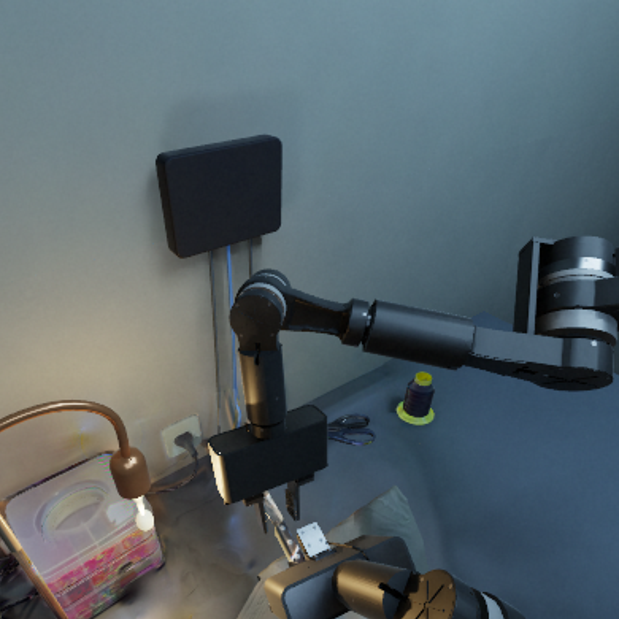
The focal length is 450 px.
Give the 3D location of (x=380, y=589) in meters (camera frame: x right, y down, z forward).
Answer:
(0.054, 0.224, 0.338)

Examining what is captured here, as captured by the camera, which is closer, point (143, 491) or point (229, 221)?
point (143, 491)

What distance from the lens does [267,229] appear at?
0.70m

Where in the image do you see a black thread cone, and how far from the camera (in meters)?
(413, 396), 0.957 meters

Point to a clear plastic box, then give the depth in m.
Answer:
[92, 583], 0.560 m

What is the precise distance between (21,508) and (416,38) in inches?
36.52

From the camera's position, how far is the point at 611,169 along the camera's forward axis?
5.066 feet

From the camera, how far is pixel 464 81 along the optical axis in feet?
3.03

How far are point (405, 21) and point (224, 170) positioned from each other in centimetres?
37.8

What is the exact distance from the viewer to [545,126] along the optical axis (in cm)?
117.9

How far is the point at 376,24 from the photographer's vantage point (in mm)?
740

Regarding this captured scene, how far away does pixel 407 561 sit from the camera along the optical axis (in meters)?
0.46

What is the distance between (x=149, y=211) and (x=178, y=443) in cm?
40.7

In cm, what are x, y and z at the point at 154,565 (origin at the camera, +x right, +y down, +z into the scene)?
(-25.0, 41.1, 64.0)

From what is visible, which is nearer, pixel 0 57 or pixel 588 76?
pixel 0 57

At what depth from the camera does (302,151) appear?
2.408ft

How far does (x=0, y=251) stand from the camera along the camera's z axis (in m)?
0.49

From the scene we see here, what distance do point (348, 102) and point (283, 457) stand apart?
543 mm
